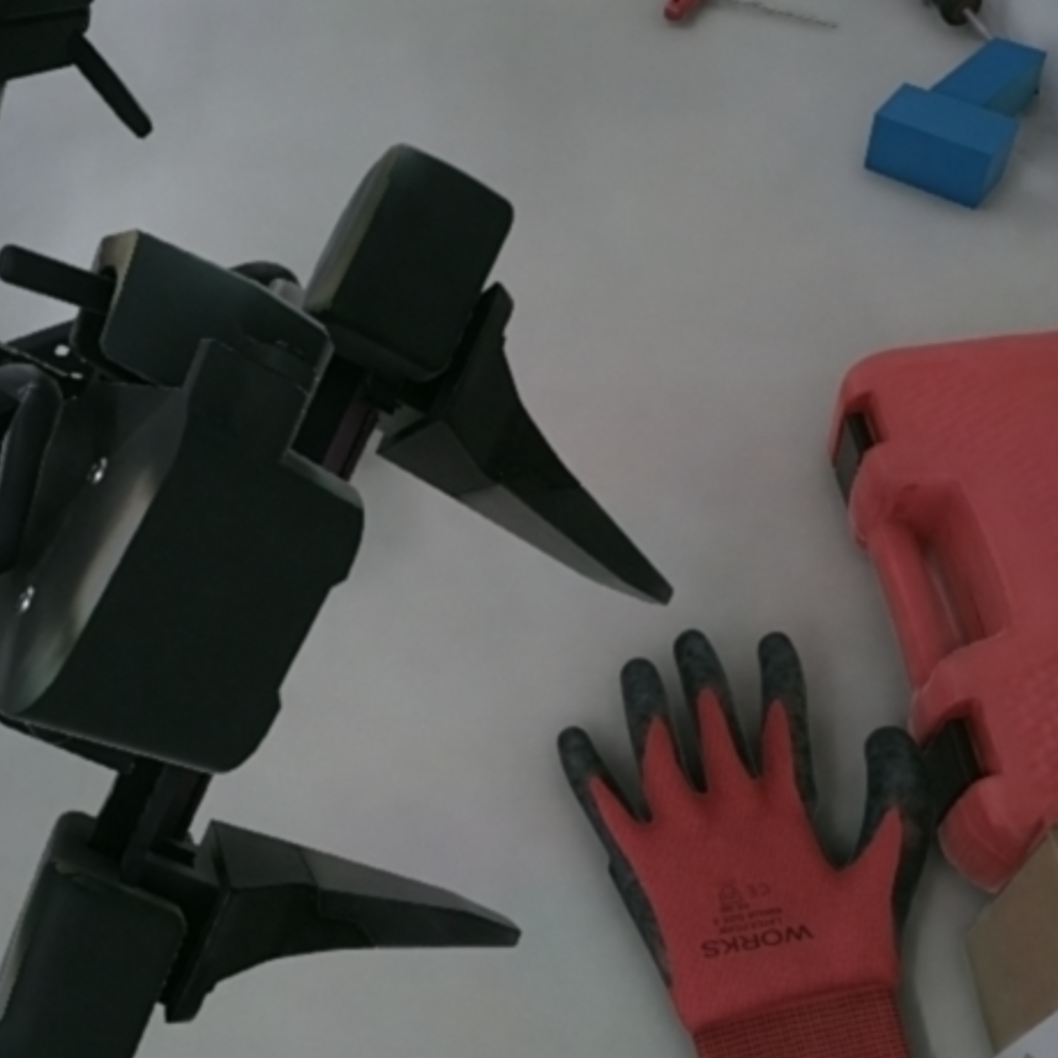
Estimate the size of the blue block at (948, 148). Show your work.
Physical size ≈ 8.7 cm
Edges: (873, 124), (1004, 167)
Size in pixels = √((1004 - 873)² + (167 - 124)²) = 138 px
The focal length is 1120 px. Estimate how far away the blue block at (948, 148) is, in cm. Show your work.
Depth = focal length × physical size / size in pixels = 1120 × 8.7 / 138 = 70.6 cm
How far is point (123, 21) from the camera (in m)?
0.96
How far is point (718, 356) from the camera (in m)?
0.68
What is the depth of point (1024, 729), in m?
0.46
